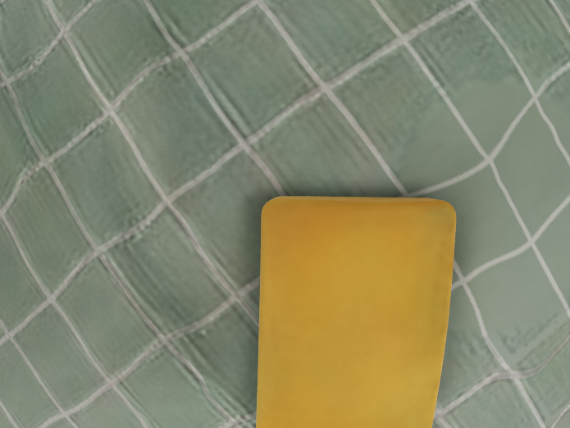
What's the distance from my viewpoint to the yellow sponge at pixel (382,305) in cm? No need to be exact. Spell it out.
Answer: Thirteen centimetres
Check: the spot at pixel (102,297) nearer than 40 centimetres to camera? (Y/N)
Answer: Y
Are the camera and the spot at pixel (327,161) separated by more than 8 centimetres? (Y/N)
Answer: Y
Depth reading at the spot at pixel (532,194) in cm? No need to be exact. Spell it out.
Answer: Sixteen centimetres
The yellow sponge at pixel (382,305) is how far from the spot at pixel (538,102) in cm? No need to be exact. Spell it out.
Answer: Eleven centimetres
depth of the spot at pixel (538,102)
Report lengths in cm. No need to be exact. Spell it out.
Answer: Sixteen centimetres
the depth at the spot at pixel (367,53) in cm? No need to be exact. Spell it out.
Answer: Sixteen centimetres
